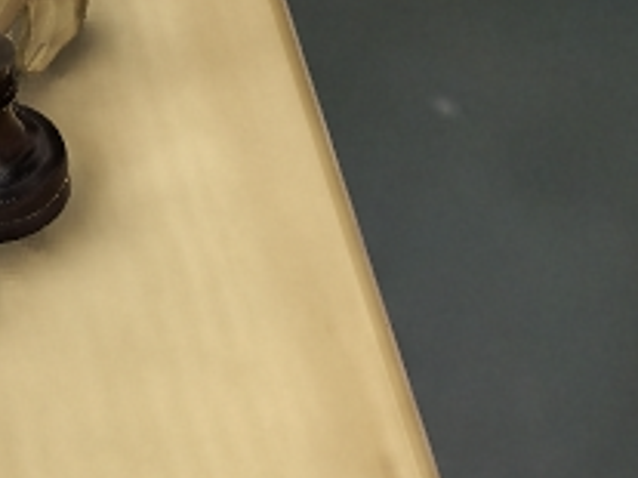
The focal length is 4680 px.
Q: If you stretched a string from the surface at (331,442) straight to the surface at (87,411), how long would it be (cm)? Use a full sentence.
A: From the surface at (331,442) to the surface at (87,411) it is 4.4 cm.
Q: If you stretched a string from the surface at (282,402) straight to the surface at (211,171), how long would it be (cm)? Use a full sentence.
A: From the surface at (282,402) to the surface at (211,171) it is 6.2 cm.
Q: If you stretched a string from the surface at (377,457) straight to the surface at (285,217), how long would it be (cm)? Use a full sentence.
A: From the surface at (377,457) to the surface at (285,217) it is 6.4 cm.
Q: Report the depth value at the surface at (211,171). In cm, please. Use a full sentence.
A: The estimated depth of the surface at (211,171) from the camera is 88.0 cm.
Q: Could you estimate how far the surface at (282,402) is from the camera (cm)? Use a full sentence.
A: Looking through the camera, the surface at (282,402) is about 83.6 cm away.
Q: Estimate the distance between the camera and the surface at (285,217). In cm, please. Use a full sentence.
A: The camera is separated from the surface at (285,217) by 87.1 cm.
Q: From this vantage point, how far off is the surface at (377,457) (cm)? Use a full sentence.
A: The distance between the lens and the surface at (377,457) is 82.6 cm.
